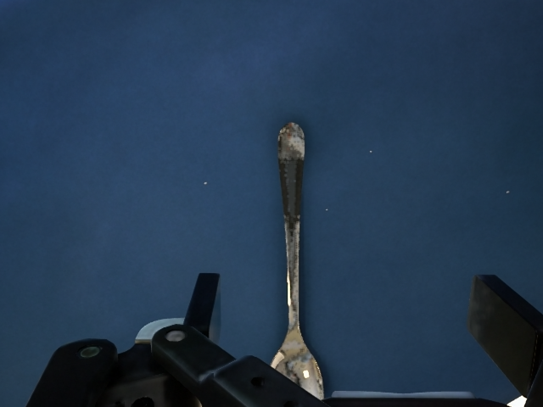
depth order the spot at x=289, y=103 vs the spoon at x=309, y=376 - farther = spoon at x=309, y=376
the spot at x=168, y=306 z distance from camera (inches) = 10
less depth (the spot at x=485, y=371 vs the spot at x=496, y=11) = spot at x=496, y=11
